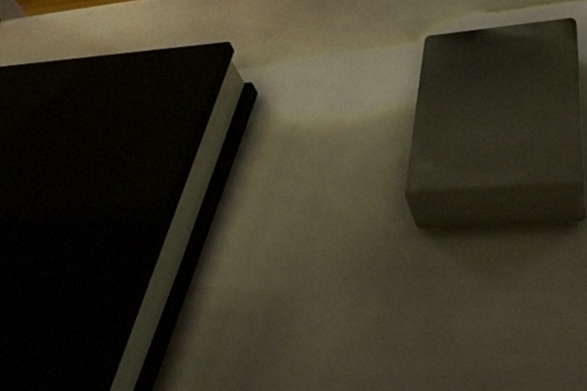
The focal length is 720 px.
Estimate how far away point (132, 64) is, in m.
0.262
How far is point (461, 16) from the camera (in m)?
0.273
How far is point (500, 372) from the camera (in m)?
0.184
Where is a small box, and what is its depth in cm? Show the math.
Location: (521, 127)
Opposite edges: (413, 127), (582, 119)
Size in the image = √((582 − 413)² + (127 − 119)²) = 169 px
Actual size ≈ 4.9 cm
Distance = focal length × actual size / size in the image = 720 × 4.9 / 169 = 20.9 cm
